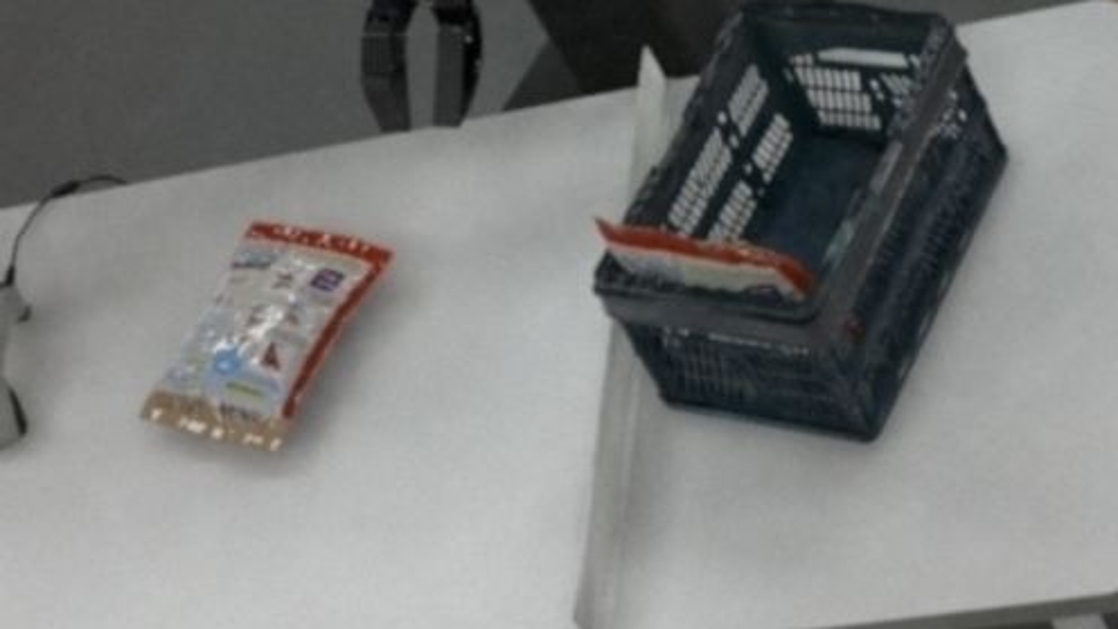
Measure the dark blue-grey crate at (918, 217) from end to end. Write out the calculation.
Physical size ≈ 35.8 cm
Endpoints: (707, 416), (899, 9)
Size in the image = √((899 - 707)² + (416 - 9)²) = 450 px
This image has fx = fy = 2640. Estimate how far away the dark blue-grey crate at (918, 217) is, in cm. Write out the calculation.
Distance from the camera = focal length · physical size / size in the image = 2640 · 35.8 / 450 = 210.0 cm
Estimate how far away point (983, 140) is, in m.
2.160
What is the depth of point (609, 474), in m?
2.077
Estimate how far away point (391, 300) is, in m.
2.337
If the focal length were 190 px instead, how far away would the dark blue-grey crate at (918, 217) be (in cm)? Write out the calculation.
Distance from the camera = focal length · physical size / size in the image = 190 · 35.8 / 450 = 15.1 cm
